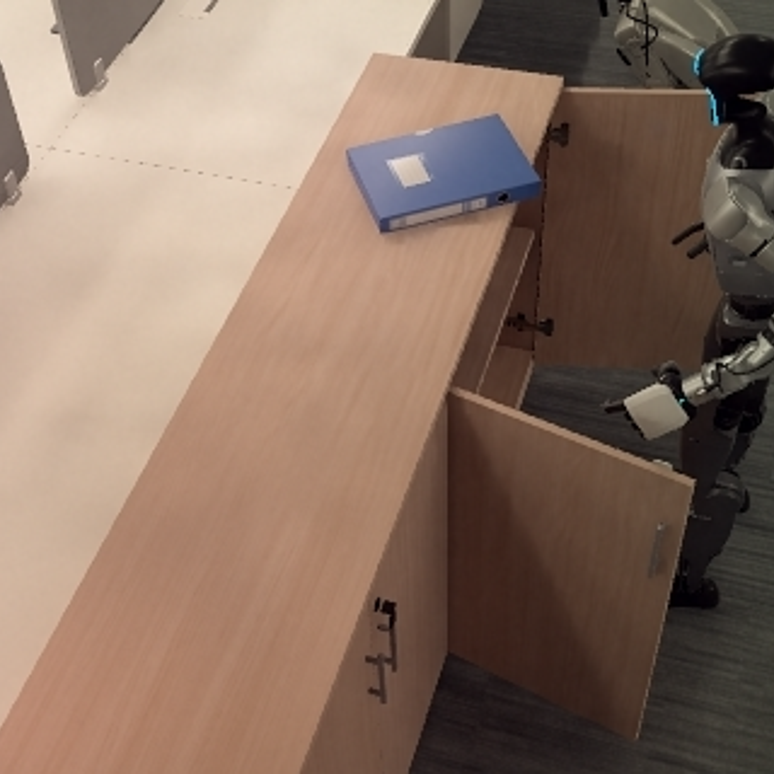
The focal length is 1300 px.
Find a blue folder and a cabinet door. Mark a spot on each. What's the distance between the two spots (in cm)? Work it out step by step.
Blue folder: pixel (405, 192), depth: about 243.4 cm
Cabinet door: pixel (605, 550), depth: about 222.9 cm
Gap in the image plane: about 72.5 cm
Depth gap = 243.4 - 222.9 = 20.5 cm
Total distance = sqrt(gap in the image plane^2 + depth gap^2) = sqrt(72.5^2 + 20.5^2) = 75.3 cm
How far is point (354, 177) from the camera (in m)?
2.528
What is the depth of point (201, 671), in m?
1.821
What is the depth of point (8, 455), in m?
2.306
